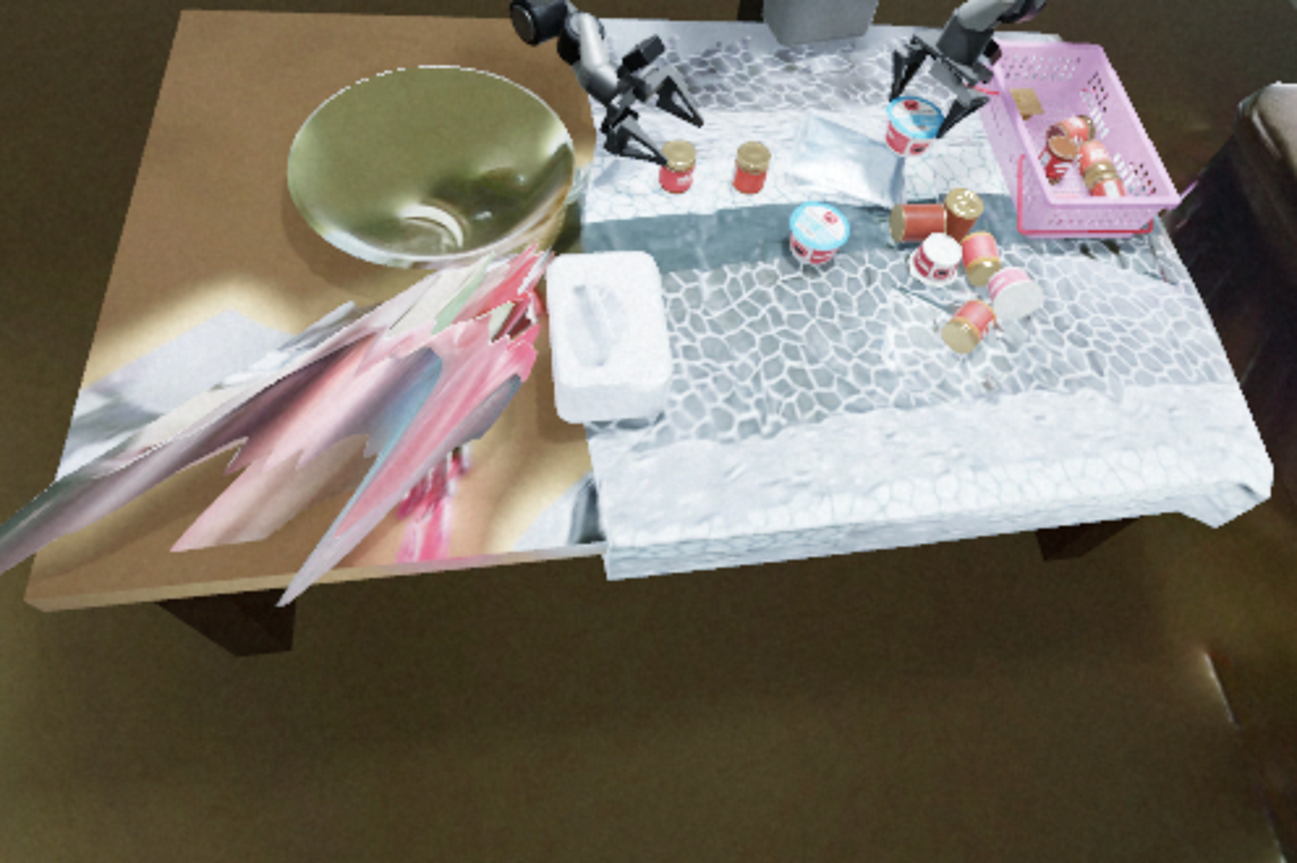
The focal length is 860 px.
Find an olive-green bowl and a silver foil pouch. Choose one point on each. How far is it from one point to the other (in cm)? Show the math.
Olive-green bowl: pixel (479, 168), depth ≈ 116.8 cm
Silver foil pouch: pixel (840, 166), depth ≈ 124.5 cm
Offset across the image ≈ 49.8 cm
Depth offset = 124.5 − 116.8 = 7.7 cm
Distance = √(offset across the image² + depth offset²) = √(49.8² + 7.7²) = 50.4 cm
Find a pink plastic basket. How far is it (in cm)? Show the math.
Position in the image: (1031, 215)
Edge pixels: (996, 161), (1137, 114)
Apparent size = √((1137 − 996)² + (161 − 114)²) = 149 px
Actual size ≈ 21.6 cm
Distance = focal length × actual size ÷ apparent size = 860 × 21.6 ÷ 149 = 124.7 cm
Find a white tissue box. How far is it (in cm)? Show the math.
Position in the image: (631, 364)
Edge pixels: (603, 253), (616, 418)
Apparent size = √((616 − 603)² + (418 − 253)²) = 166 px
Actual size ≈ 19.3 cm
Distance = focal length × actual size ÷ apparent size = 860 × 19.3 ÷ 166 = 100.0 cm
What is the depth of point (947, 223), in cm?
121.1
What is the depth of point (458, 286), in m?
0.939
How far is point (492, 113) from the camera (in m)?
1.195
